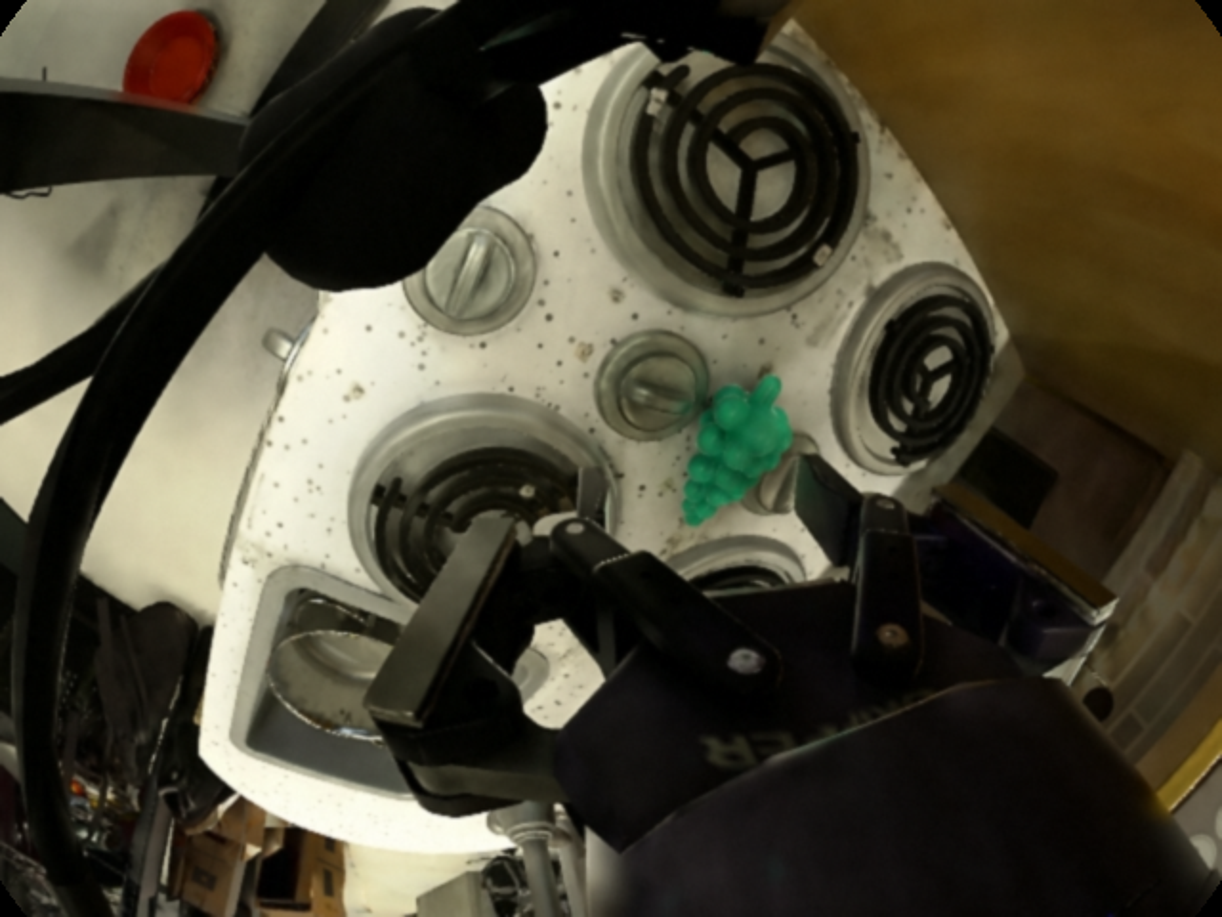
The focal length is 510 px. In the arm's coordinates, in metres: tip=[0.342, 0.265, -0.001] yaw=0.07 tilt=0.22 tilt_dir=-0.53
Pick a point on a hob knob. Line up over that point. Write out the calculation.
Hob knob: at (455, 272)
Where the gripper would land: (651, 408)
Gap right in the picture ≈ -0.074 m
Gap up in the picture ≈ 0.065 m
Picture right, in the arm's axes = (cos(yaw), sin(yaw)) = (cos(0.07), sin(0.07)) = (0.998, 0.070)
Picture up, in the arm's axes = (-sin(yaw), cos(yaw)) = (-0.070, 0.998)
Move = gap right × picture right + gap up × picture up = -0.074 × (0.998, 0.070) + 0.065 × (-0.070, 0.998) = (-0.078, 0.060) m
Goal = tip + move = (0.342, 0.265) + (-0.078, 0.060) = (0.264, 0.325) m
Distance to move = √((-0.078)² + 0.060²) = 0.098 m
Lined up already (within 0.02 m)? 0.098 ≥ 0.02, so no
